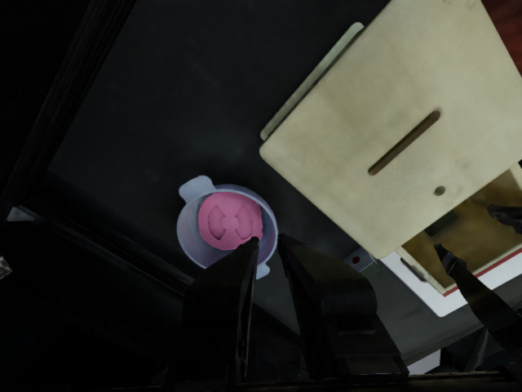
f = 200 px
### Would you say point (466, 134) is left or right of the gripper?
right

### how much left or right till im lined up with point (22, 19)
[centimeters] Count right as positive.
-19.1

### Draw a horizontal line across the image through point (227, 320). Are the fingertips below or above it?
above

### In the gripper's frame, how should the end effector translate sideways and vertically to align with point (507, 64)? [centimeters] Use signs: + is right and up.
[15.0, 11.4]

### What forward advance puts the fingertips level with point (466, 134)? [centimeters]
2.2

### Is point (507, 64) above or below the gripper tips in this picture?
above

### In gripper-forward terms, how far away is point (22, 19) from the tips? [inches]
3.1

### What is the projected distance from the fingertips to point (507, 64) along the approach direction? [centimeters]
2.3

